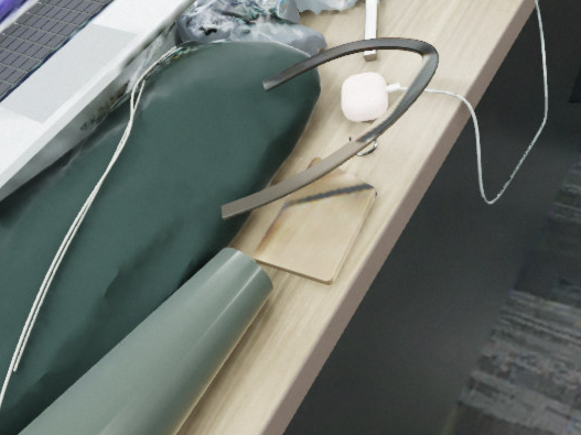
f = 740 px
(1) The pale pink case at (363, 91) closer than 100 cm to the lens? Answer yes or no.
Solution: Yes.
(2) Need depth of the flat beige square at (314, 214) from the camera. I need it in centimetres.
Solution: 67.7 cm.
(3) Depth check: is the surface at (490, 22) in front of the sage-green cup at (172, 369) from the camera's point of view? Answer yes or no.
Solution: No.
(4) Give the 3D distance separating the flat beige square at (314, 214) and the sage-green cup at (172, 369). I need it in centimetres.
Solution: 20.1 cm.
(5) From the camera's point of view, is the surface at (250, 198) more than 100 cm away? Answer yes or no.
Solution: No.
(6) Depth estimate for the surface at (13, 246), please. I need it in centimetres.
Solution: 66.9 cm.
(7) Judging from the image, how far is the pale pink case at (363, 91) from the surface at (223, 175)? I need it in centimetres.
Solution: 17.0 cm.
